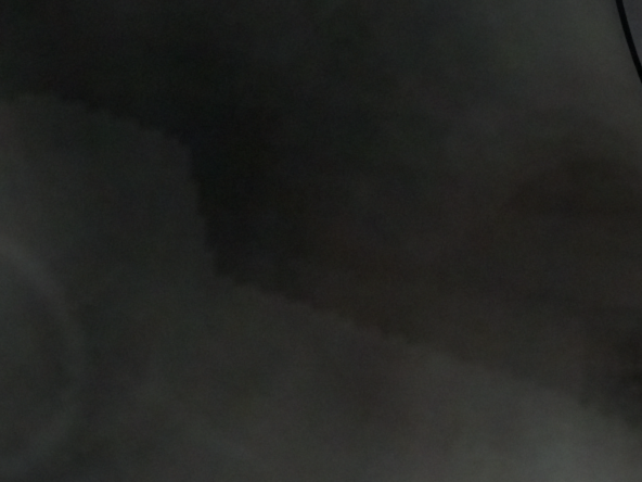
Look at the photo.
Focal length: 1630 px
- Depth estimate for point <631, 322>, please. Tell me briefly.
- Somewhere near 164 millimetres.
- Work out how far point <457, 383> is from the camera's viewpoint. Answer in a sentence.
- It's roughly 168 millimetres from the lens.
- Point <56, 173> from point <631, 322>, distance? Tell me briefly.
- roughly 60 millimetres
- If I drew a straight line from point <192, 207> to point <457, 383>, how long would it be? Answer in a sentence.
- My estimate is 32 millimetres.
